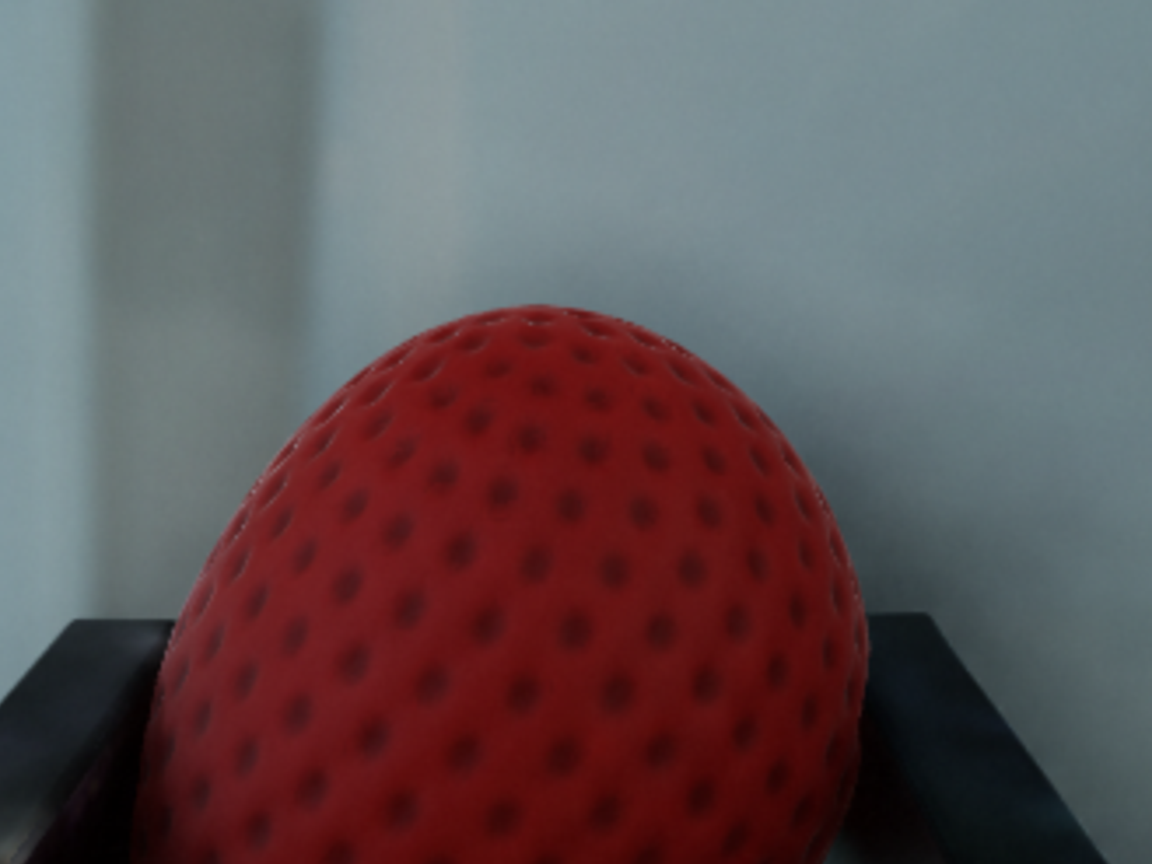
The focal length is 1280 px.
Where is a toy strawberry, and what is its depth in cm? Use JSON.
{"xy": [397, 781], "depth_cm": 5.9}
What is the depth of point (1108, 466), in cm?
9.0
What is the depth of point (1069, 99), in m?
0.09
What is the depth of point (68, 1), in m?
0.11
